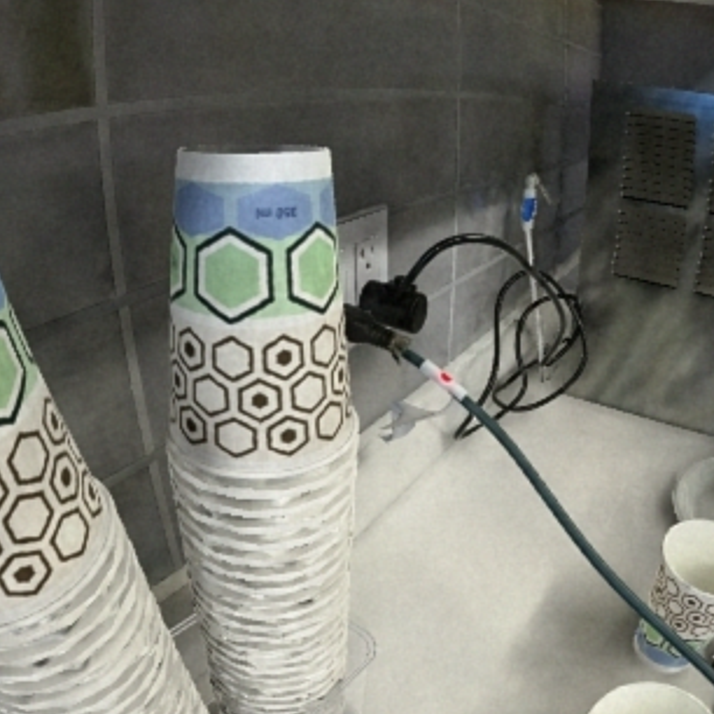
Q1. How far is point (540, 148) from me, looking through this camera?
A1. Approximately 785 millimetres.

Q2. Tell me the distance from the camera to point (474, 38).
A2. Approximately 551 millimetres.

Q3. in the picture how much farther away point (666, 248) is than point (330, 87)
A3. Approximately 268 millimetres.

Q4. Please tell me whether point (710, 526) or point (222, 3) is farther from the camera.
A4. Point (710, 526).

Q5. Point (414, 80) is how far from point (666, 248)?
A5. Approximately 403 millimetres.

Q6. How far back from the lens is point (414, 80)?
A6. Approximately 477 millimetres.

